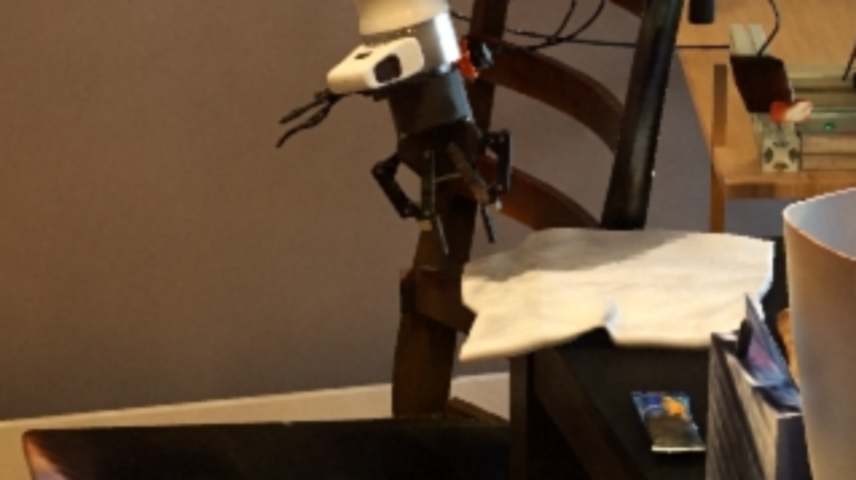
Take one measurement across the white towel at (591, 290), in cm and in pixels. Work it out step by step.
Physical size ≈ 30.2 cm
Endpoints: (462, 298), (772, 281)
Size in pixels = √((772 − 462)² + (298 − 281)²) = 310 px
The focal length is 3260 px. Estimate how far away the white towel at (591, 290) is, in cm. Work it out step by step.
Distance from the camera = focal length × physical size / size in pixels = 3260 × 30.2 / 310 = 317.6 cm
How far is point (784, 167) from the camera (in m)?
3.544
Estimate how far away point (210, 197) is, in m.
4.440
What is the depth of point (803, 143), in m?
3.528
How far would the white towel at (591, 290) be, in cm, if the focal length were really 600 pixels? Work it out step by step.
Distance from the camera = focal length × physical size / size in pixels = 600 × 30.2 / 310 = 58.5 cm
